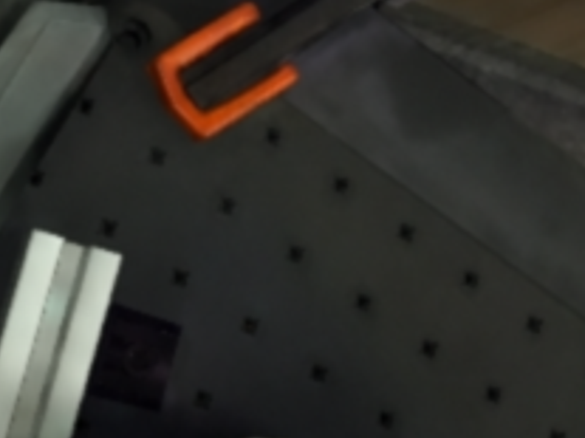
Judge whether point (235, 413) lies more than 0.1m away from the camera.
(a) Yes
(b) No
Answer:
a
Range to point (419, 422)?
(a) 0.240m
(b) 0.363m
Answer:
b
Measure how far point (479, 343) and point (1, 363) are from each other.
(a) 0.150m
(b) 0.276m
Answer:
a
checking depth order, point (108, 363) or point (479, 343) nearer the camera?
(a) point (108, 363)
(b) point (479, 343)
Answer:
a
